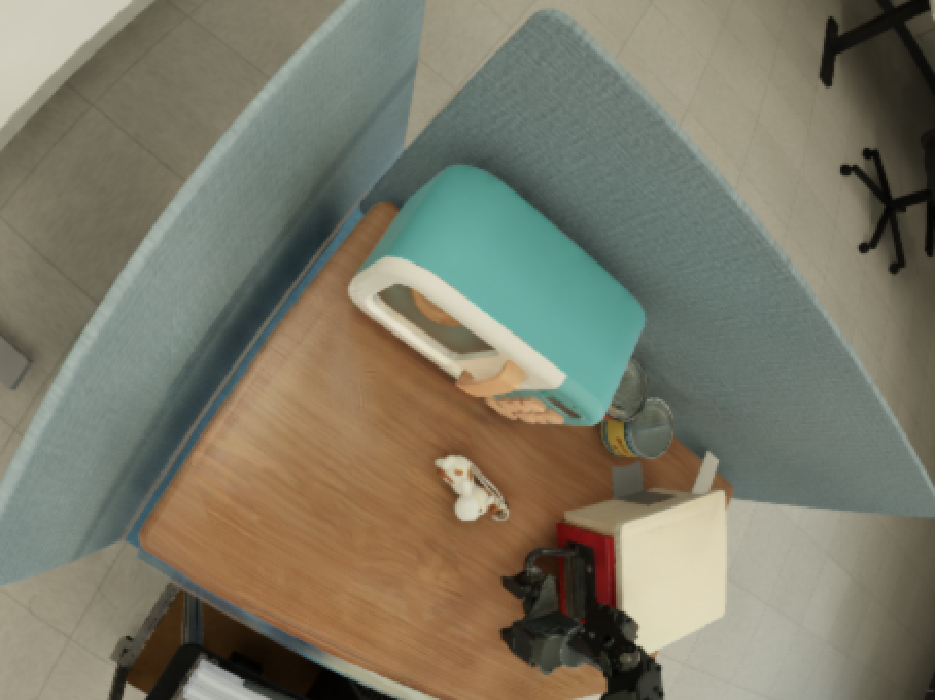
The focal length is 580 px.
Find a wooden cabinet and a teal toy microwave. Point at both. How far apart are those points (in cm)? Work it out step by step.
Wooden cabinet: at (666, 550), depth ≈ 49.5 cm
Teal toy microwave: at (435, 285), depth ≈ 38.2 cm
Offset across the image ≈ 32.9 cm
Depth offset = 49.5 − 38.2 = 11.3 cm
Straight-line distance = √(offset across the image² + depth offset²) = √(32.9² + 11.3²) = 34.8 cm
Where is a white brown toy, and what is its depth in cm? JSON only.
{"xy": [466, 507], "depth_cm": 49.9}
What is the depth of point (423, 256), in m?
0.385
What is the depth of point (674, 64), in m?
1.760
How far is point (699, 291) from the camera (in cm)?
42.8
